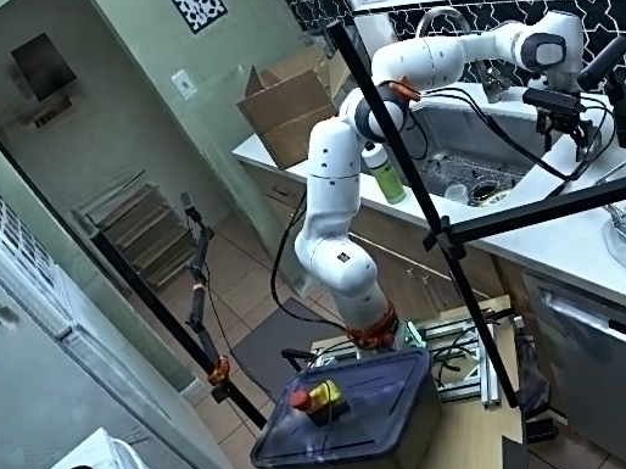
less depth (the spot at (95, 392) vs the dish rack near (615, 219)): dish rack near (615, 219)
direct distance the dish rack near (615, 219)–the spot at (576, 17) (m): 0.44
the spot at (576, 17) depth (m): 1.09
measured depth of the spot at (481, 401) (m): 1.17
